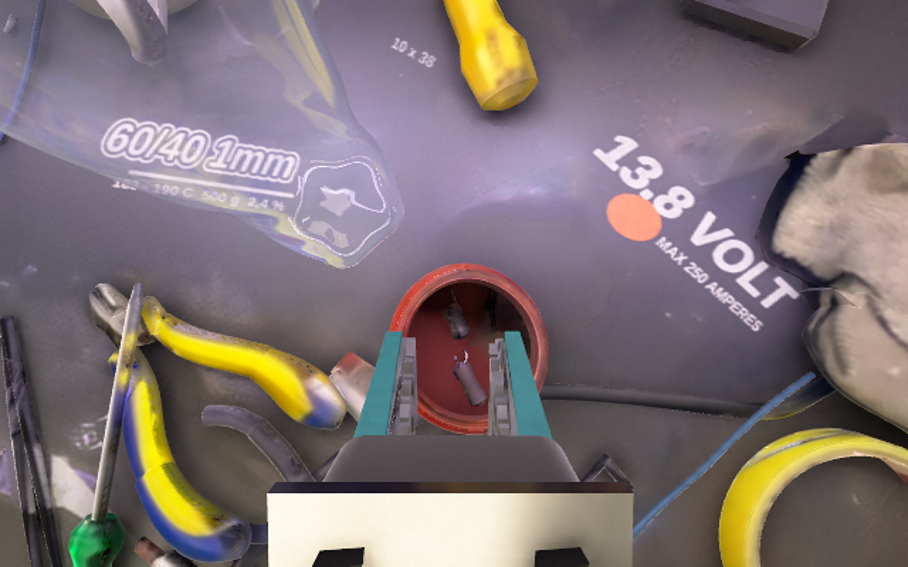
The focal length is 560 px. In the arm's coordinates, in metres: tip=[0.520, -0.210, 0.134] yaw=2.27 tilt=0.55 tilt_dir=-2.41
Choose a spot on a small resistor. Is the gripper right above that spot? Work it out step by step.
Small resistor: at (470, 386)
Spot straight below the gripper: (456, 357)
Error right in the image ≈ 0.005 m
Error up in the image ≈ -0.011 m
Image right, in the arm's axes = (cos(yaw), sin(yaw)) = (cos(2.27), sin(2.27)) = (-0.644, 0.765)
Image up, in the arm's axes = (-sin(yaw), cos(yaw)) = (-0.765, -0.644)
Move = error right × image right + error up × image up = 0.005 × (-0.644, 0.765) + (-0.011) × (-0.765, -0.644) = (0.005, 0.011) m
New position = tip + move = (0.520, -0.210) + (0.005, 0.011) = (0.525, -0.199) m
Distance to move = √(0.005² + 0.011²) = 0.012 m
Lined up (within 0.02 m)? 0.012 < 0.02, so yes
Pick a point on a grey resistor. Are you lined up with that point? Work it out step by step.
Grey resistor: at (458, 322)
Spot straight below the gripper: (456, 357)
Error right in the image ≈ 0.001 m
Error up in the image ≈ 0.012 m
Image right, in the arm's axes = (cos(yaw), sin(yaw)) = (cos(2.27), sin(2.27)) = (-0.644, 0.765)
Image up, in the arm's axes = (-sin(yaw), cos(yaw)) = (-0.765, -0.644)
Move = error right × image right + error up × image up = 0.001 × (-0.644, 0.765) + 0.012 × (-0.765, -0.644) = (-0.010, -0.007) m
New position = tip + move = (0.520, -0.210) + (-0.010, -0.007) = (0.510, -0.217) m
Distance to move = √((-0.010)² + (-0.007)²) = 0.012 m
Lined up (within 0.02 m)? 0.012 < 0.02, so yes
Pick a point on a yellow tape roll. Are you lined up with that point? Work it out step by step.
Yellow tape roll: at (798, 448)
Spot straight below the gripper: (456, 357)
Error right in the image ≈ 0.131 m
Error up in the image ≈ -0.036 m
Image right, in the arm's axes = (cos(yaw), sin(yaw)) = (cos(2.27), sin(2.27)) = (-0.644, 0.765)
Image up, in the arm's axes = (-sin(yaw), cos(yaw)) = (-0.765, -0.644)
Move = error right × image right + error up × image up = 0.131 × (-0.644, 0.765) + (-0.036) × (-0.765, -0.644) = (-0.057, 0.123) m
New position = tip + move = (0.520, -0.210) + (-0.057, 0.123) = (0.463, -0.087) m
Distance to move = √((-0.057)² + 0.123²) = 0.136 m
Lined up (within 0.02 m)? 0.136 ≥ 0.02, so no
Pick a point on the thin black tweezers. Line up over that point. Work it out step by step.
Thin black tweezers: at (16, 391)
Spot straight below the gripper: (456, 357)
Error right in the image ≈ -0.180 m
Error up in the image ≈ -0.016 m
Image right, in the arm's axes = (cos(yaw), sin(yaw)) = (cos(2.27), sin(2.27)) = (-0.644, 0.765)
Image up, in the arm's axes = (-sin(yaw), cos(yaw)) = (-0.765, -0.644)
Move = error right × image right + error up × image up = -0.180 × (-0.644, 0.765) + (-0.016) × (-0.765, -0.644) = (0.128, -0.127) m
New position = tip + move = (0.520, -0.210) + (0.128, -0.127) = (0.648, -0.337) m
Distance to move = √(0.128² + (-0.127)²) = 0.180 m
Lined up to begin with (within 0.02 m)? 0.180 ≥ 0.02, so no
